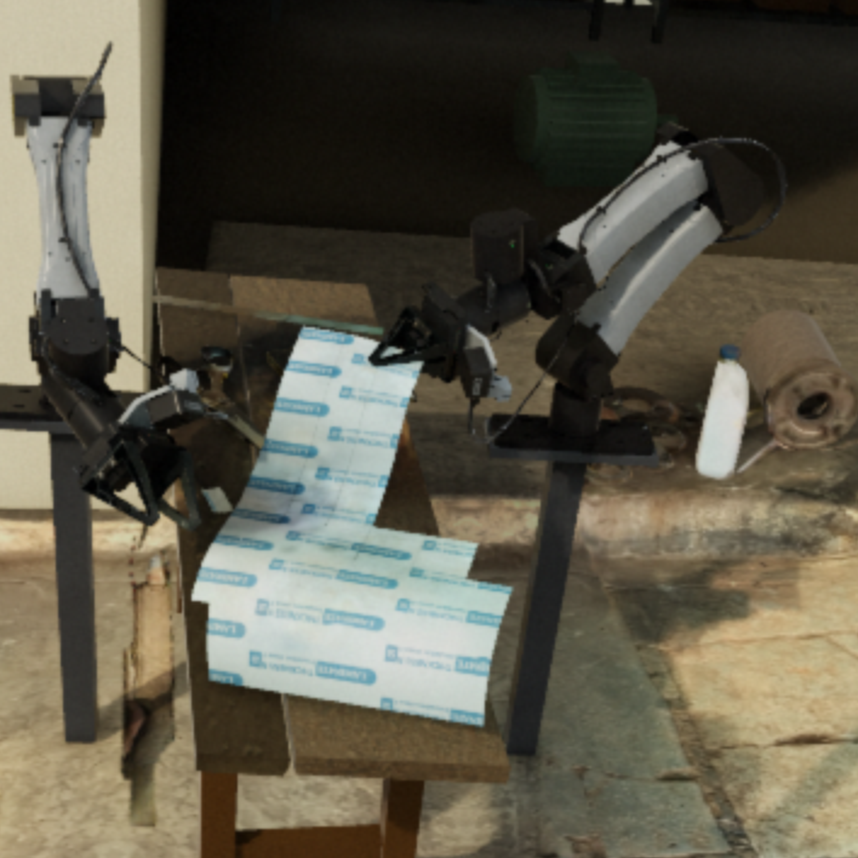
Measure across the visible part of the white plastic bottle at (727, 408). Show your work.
True size ≈ 19.5 cm
Edge pixels: (712, 474), (738, 364)
Apparent size = √((738 - 712)² + (474 - 364)²) = 113 px
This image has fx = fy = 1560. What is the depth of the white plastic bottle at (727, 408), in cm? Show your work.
Depth = focal length · true size / apparent size = 1560 · 19.5 / 113 = 269.2 cm
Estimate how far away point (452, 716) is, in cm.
142.5
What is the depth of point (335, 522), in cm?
155.5
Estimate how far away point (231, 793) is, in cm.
171.1
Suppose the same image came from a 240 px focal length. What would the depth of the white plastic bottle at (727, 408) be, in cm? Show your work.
Depth = focal length · true size / apparent size = 240 · 19.5 / 113 = 41.4 cm
